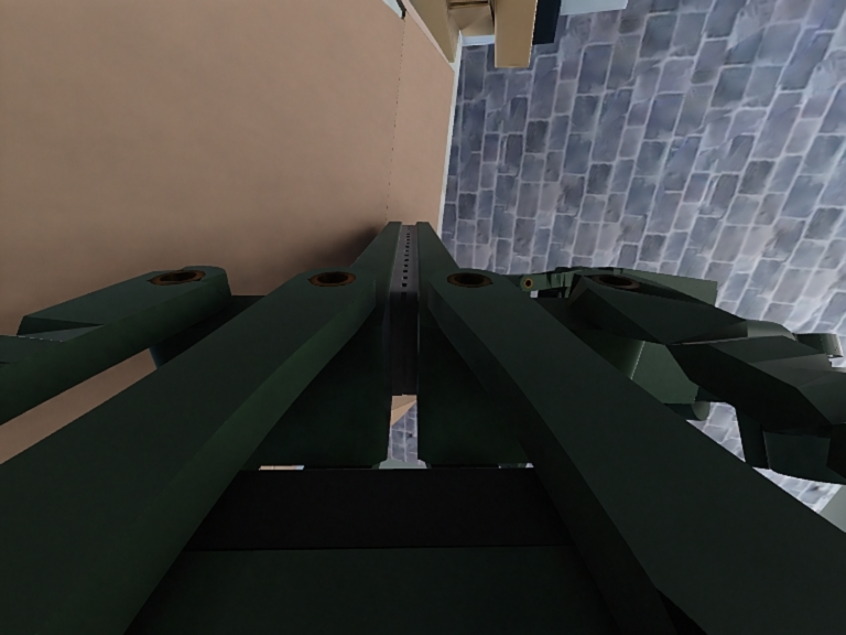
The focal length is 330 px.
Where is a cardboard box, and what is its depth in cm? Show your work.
Location: (520, 14)
Opposite edges: (494, 33), (532, 33)
Size in pixels = 532 - 494 = 38 px
Actual size ≈ 3.8 cm
Distance = focal length * actual size / size in pixels = 330 * 3.8 / 38 = 33.0 cm
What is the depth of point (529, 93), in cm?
85.2
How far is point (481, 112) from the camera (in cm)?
89.9
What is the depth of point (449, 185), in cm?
99.7
